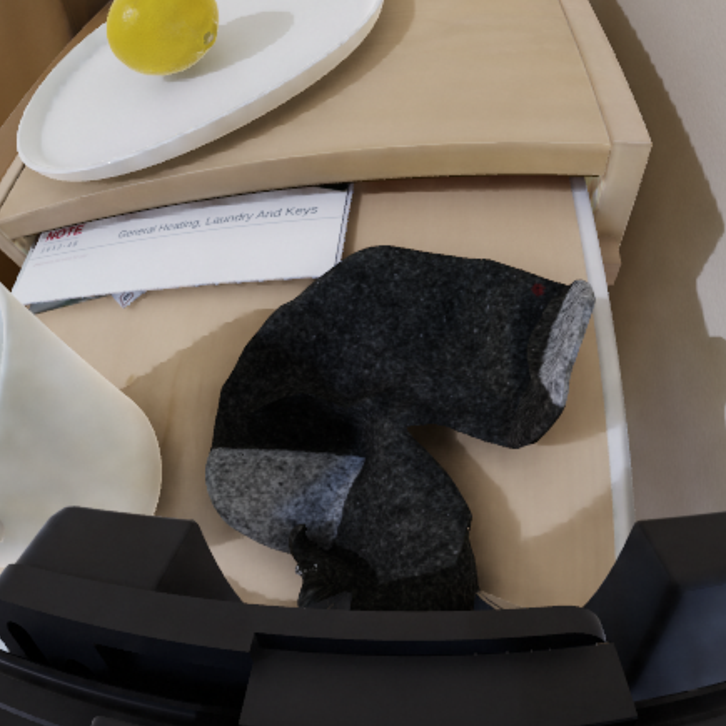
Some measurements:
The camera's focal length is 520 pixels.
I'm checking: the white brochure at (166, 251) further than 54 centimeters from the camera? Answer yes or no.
No.
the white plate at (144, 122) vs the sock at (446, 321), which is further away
The white plate.
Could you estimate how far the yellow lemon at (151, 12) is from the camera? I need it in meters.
Around 0.218 meters.
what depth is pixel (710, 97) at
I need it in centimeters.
Around 27.4 centimeters.
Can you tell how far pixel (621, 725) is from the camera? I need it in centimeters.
Around 2.7 centimeters.
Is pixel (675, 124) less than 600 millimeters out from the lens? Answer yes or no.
Yes.
